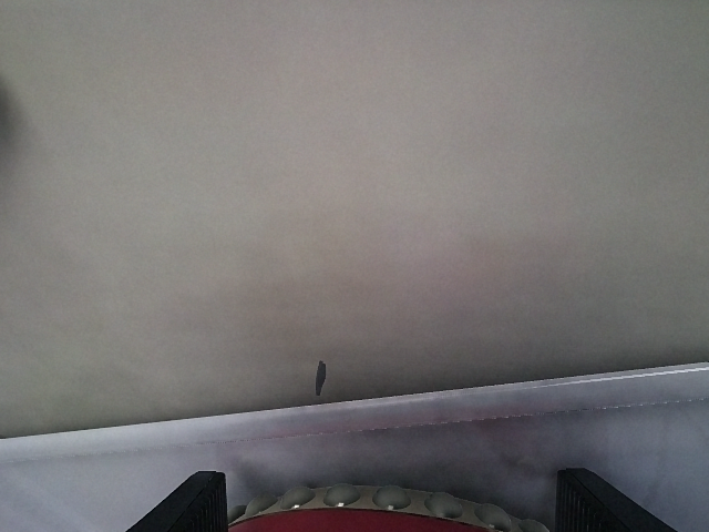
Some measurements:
Q: What's the camera depth reading for point column 243, row 471? Answer in a sentence.
A: As far as I can tell, point column 243, row 471 is 5.4 inches from the camera.
Q: Estimate the distance that separates point column 79, row 169 and point column 319, row 123. Answer in a sentence.
A: The segment joining point column 79, row 169 and point column 319, row 123 has a length of 1.6 inches.
Q: Where along the depth axis is point column 412, row 205, counting from the camera? Answer in a sentence.
A: As far as I can tell, point column 412, row 205 is 3.2 inches from the camera.
